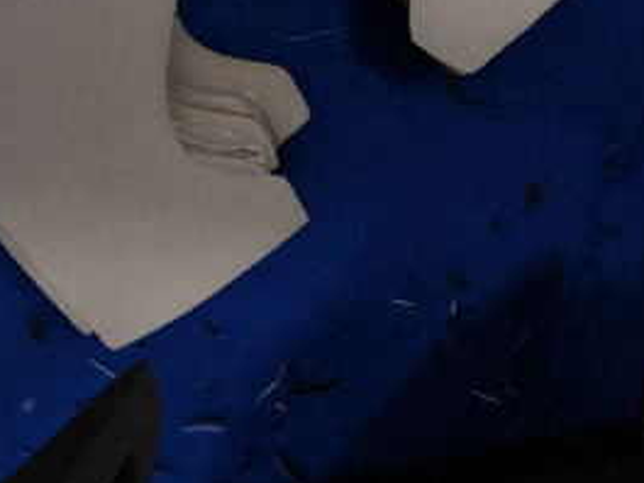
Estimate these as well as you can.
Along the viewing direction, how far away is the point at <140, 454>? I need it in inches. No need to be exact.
5
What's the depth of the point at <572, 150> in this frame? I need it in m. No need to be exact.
0.30
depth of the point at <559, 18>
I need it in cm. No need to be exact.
27
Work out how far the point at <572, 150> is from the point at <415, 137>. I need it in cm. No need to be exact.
7
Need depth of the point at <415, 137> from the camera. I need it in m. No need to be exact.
0.29
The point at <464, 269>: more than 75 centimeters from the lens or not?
No
